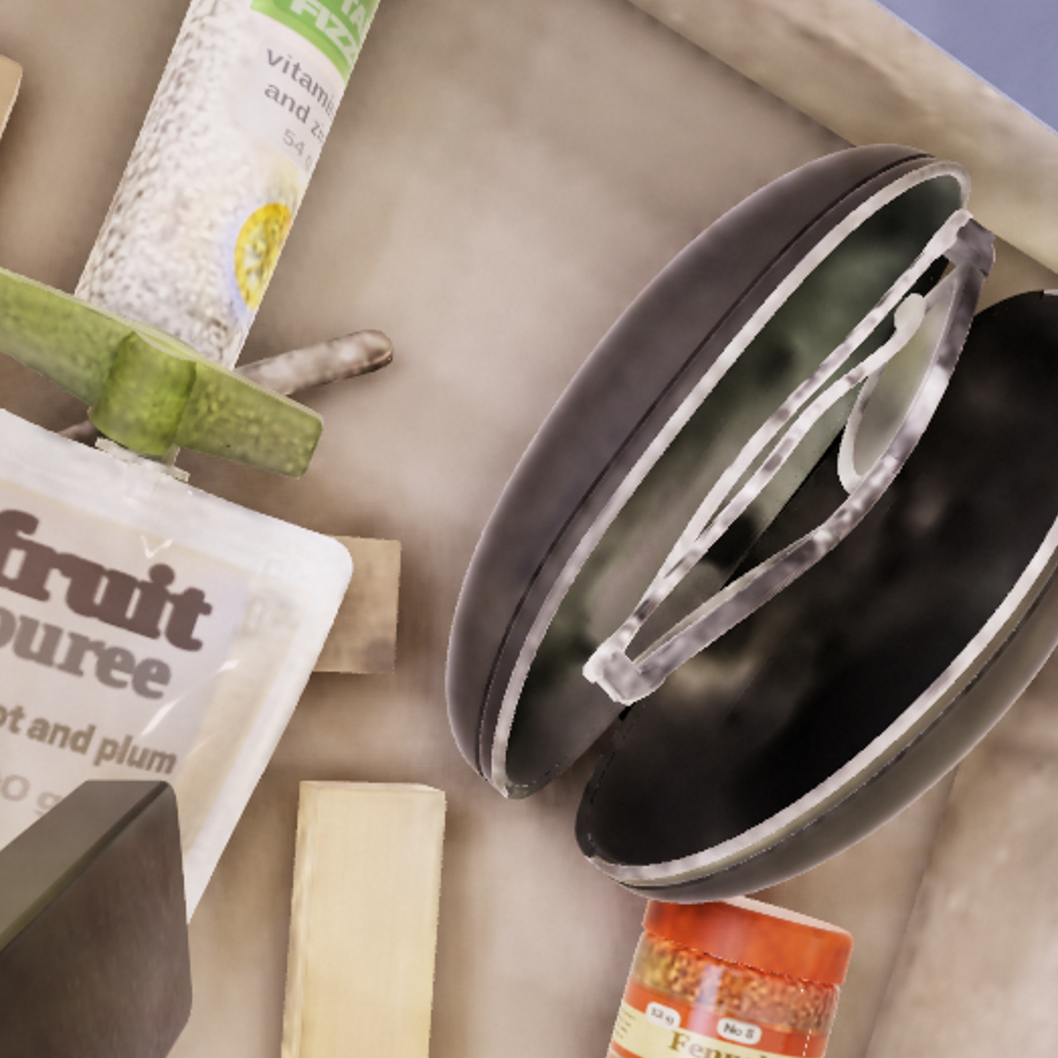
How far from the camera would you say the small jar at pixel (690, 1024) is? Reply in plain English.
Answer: About 0.286 m.
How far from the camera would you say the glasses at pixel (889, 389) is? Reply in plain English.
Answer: About 0.322 m.
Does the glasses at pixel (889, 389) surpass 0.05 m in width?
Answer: no
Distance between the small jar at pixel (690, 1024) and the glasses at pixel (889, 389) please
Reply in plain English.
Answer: Approximately 0.143 m.
